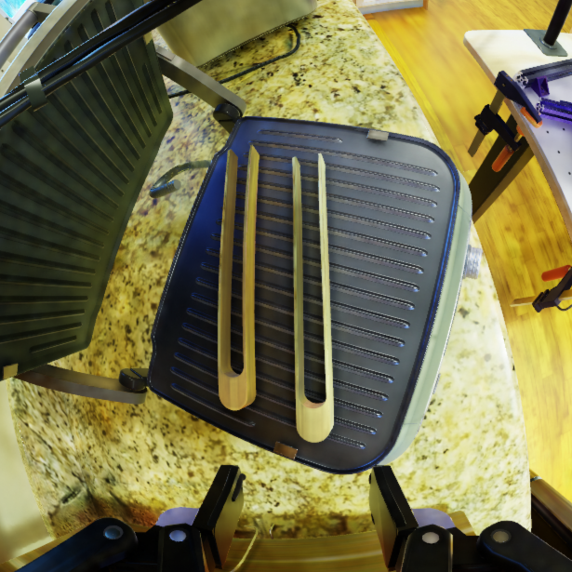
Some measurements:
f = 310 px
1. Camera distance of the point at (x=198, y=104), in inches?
16.5 inches
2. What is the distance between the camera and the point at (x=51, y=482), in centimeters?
32.0 centimeters
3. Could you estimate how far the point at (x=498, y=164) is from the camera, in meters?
0.476 meters
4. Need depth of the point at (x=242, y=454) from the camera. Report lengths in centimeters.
32.8 centimeters
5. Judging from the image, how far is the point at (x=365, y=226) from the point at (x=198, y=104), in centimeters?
35.8 centimeters
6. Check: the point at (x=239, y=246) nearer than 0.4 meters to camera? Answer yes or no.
Yes
